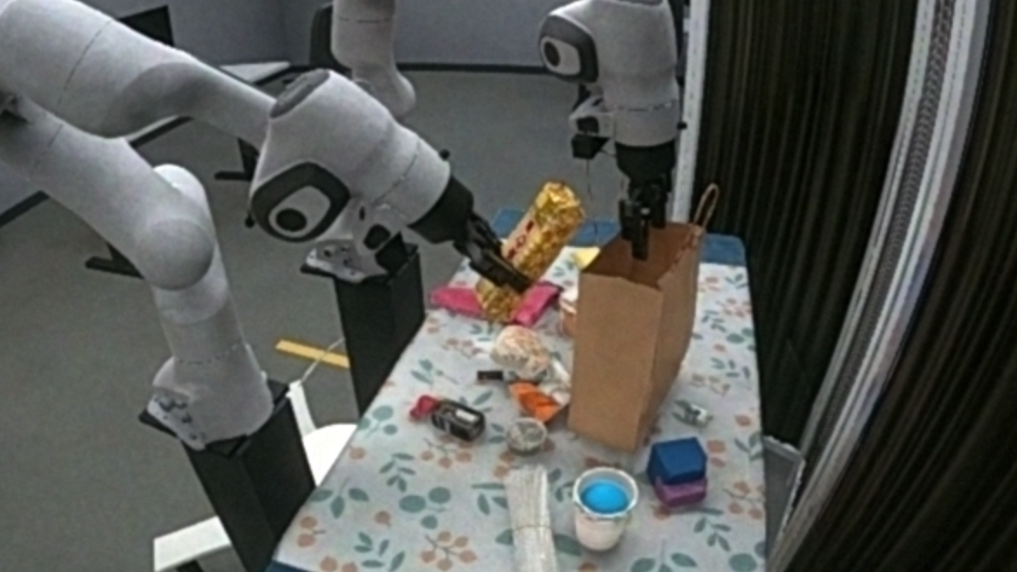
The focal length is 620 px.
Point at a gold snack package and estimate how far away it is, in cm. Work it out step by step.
Position in the image: (554, 201)
Opposite edges: (484, 316), (572, 192)
Span in pixels = √((572 − 484)² + (316 − 192)²) = 152 px
Physical span ≈ 18.0 cm
Distance = focal length × physical span / span in pixels = 620 × 18.0 / 152 = 73.4 cm
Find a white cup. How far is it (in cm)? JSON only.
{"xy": [589, 534], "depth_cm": 67.4}
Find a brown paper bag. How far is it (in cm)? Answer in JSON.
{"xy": [637, 302], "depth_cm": 71.9}
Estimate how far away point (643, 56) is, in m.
0.602
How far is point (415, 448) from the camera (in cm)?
85.7
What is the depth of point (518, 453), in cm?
82.9
